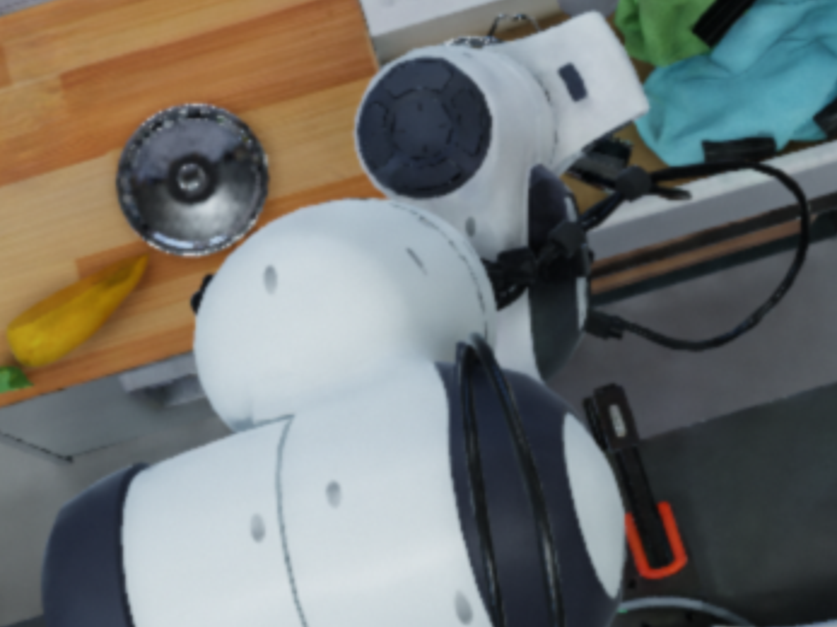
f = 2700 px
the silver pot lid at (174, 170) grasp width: 0.10 meters
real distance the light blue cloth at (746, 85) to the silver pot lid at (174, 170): 0.38 meters
